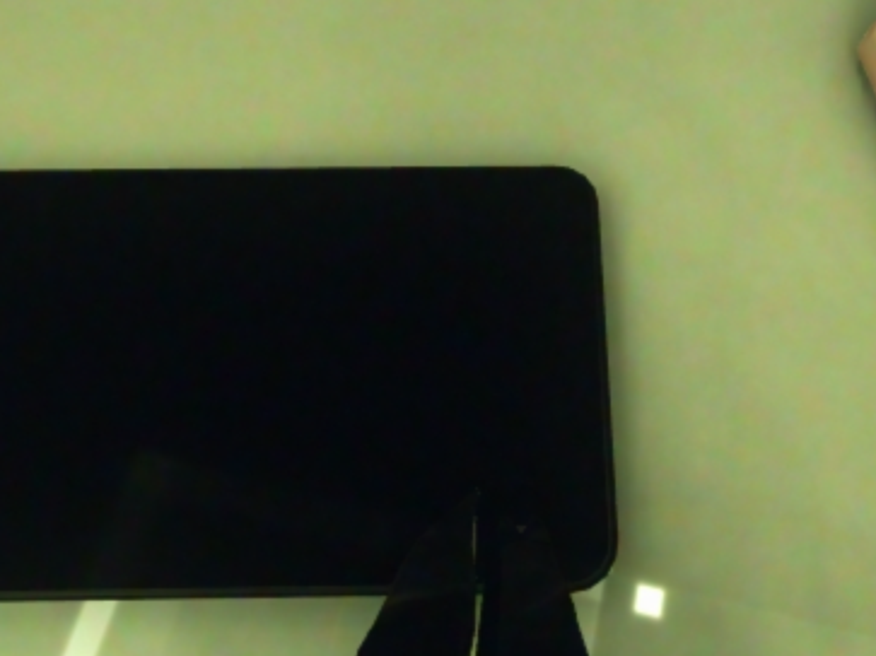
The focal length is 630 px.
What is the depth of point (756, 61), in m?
0.157
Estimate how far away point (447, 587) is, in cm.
7.1
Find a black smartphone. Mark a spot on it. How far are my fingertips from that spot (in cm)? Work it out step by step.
Where the fingertips would meet: pixel (488, 535), depth: about 8.8 cm
Black smartphone: pixel (310, 307), depth: about 12.8 cm
Ahead = object depth - fingertip depth = 12.8 - 8.8 = 4.0 cm
Right of the fingertips: about -3.8 cm
Down from the fingertips: about -3.1 cm
Straight-line distance = sqrt(ahead^2 + right^2 + down^2) = sqrt(4.0^2 + (-3.8)^2 + (-3.1)^2) = 6.3 cm
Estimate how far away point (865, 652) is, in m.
0.116
